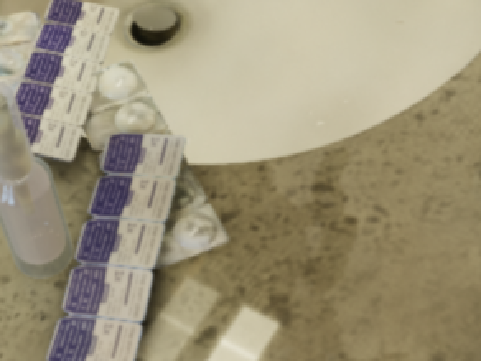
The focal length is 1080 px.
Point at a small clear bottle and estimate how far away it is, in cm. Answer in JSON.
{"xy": [38, 257], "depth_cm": 56.4}
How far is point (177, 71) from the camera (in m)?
0.869
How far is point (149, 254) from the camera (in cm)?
56.8
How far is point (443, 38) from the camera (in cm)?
79.8
